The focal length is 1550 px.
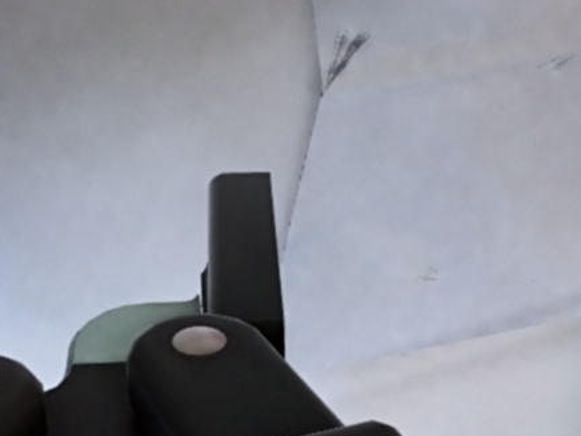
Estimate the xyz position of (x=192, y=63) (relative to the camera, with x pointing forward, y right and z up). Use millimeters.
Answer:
(247, -16, 25)

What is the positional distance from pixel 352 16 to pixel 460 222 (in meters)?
0.070

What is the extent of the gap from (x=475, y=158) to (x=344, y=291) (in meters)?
0.056

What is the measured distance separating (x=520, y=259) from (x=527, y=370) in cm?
6.3

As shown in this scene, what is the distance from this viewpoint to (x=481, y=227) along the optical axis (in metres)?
0.295

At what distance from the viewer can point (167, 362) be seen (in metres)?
0.120

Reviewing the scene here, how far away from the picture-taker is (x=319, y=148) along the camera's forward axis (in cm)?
26.8

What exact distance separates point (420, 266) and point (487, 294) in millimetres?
19

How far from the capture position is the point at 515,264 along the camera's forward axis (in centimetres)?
30.9

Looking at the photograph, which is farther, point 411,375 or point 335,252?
point 411,375

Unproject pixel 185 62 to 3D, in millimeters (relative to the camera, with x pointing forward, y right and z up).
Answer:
(247, -17, 25)

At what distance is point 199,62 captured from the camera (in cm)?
24.7

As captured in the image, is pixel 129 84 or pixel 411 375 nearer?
pixel 129 84

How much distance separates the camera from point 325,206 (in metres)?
0.286

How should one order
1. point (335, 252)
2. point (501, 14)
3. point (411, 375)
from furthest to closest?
1. point (411, 375)
2. point (335, 252)
3. point (501, 14)

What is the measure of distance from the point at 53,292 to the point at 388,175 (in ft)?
0.267

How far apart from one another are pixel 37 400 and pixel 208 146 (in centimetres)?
15.5

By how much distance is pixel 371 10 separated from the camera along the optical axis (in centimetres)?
23.3

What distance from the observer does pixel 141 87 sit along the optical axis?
0.252 metres

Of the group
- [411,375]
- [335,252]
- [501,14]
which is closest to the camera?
[501,14]

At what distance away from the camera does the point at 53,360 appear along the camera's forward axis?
348 millimetres

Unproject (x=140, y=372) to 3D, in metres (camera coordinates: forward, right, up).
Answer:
(0.120, -0.012, -0.012)
